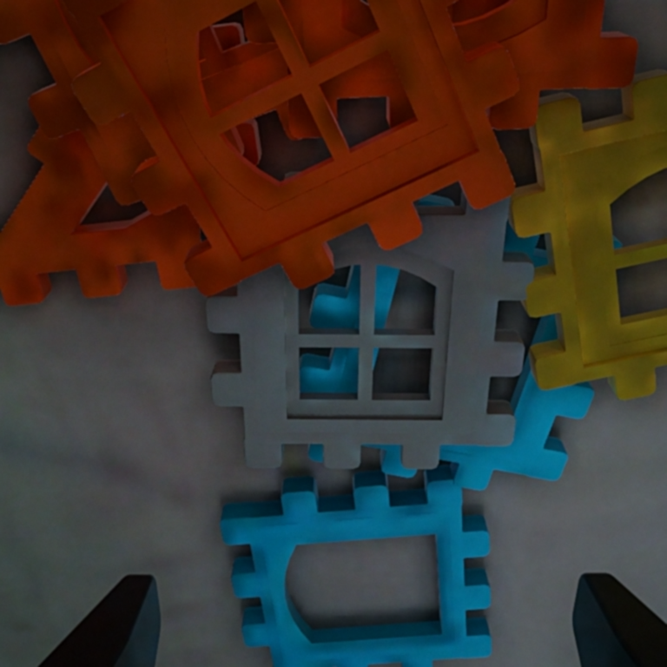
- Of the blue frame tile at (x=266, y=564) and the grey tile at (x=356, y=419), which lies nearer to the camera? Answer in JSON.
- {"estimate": "grey tile"}
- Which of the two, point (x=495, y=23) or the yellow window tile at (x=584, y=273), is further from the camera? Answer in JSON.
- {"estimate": "yellow window tile at (x=584, y=273)"}
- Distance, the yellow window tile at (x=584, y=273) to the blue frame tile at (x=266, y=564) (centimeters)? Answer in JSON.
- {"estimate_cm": 9}
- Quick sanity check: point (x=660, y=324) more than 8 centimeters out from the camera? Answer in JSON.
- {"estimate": true}
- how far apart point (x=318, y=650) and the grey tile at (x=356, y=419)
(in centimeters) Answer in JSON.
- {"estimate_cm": 6}
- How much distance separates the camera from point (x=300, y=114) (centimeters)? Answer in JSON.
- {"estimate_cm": 11}
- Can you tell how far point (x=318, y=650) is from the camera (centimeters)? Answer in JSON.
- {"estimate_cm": 17}
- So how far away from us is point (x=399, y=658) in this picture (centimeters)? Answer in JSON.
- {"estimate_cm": 17}
